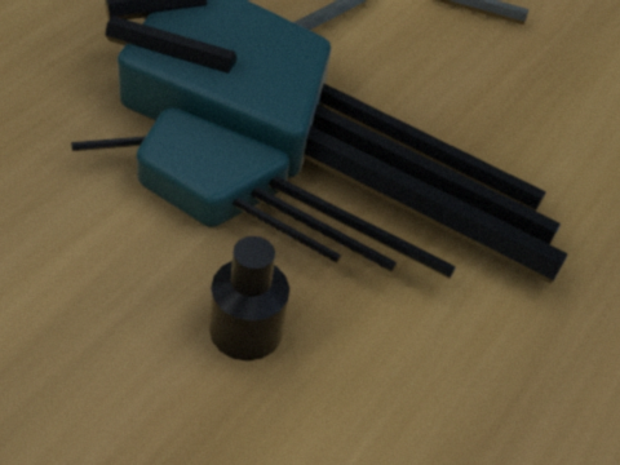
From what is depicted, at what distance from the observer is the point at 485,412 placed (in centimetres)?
22.4

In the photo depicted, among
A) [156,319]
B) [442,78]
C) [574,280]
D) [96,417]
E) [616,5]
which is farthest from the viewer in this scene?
[616,5]

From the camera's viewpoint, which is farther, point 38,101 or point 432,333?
point 38,101

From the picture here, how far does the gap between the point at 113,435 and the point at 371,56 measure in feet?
0.550

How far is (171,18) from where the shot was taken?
282mm

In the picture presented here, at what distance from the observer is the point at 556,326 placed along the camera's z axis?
0.244m

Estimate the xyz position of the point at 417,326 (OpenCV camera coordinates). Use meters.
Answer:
(0.029, 0.025, 0.239)

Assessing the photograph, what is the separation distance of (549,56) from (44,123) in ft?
0.591

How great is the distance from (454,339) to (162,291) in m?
0.079

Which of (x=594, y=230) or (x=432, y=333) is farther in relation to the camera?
(x=594, y=230)

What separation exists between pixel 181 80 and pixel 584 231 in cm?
12.9

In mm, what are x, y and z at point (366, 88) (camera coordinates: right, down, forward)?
(19, -49, 301)

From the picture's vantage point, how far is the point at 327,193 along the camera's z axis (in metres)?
0.267

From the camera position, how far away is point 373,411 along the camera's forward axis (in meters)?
0.220

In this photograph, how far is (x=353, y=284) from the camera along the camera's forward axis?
245 mm

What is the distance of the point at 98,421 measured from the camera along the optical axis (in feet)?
0.687

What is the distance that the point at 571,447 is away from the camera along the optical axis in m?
0.220
